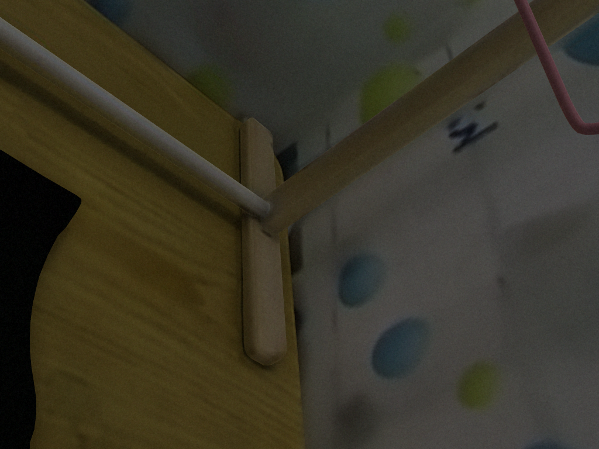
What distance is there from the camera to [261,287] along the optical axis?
16.67 inches

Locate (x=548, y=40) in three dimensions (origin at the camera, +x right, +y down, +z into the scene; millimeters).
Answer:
(132, -98, 378)

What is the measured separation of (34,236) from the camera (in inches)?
12.01

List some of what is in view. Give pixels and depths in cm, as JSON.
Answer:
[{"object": "pink wire hanger", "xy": [563, 104], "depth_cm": 22.4}]

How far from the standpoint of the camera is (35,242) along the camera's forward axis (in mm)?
304

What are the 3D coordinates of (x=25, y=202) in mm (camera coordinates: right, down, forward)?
(-120, -10, 311)

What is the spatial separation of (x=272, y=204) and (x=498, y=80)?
161 mm

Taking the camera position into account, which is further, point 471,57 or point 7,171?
point 471,57

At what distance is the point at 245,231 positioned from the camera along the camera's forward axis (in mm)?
463

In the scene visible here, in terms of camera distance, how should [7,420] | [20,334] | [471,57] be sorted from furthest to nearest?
1. [471,57]
2. [20,334]
3. [7,420]

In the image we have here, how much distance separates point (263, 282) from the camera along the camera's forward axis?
428mm

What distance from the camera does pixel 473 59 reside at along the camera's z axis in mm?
399

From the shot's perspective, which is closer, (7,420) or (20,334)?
(7,420)

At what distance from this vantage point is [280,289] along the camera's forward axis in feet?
1.44

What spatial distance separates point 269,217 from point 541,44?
25.8cm

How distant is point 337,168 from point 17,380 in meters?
0.23

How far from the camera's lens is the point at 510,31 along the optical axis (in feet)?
1.27

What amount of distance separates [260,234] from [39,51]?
0.561 ft
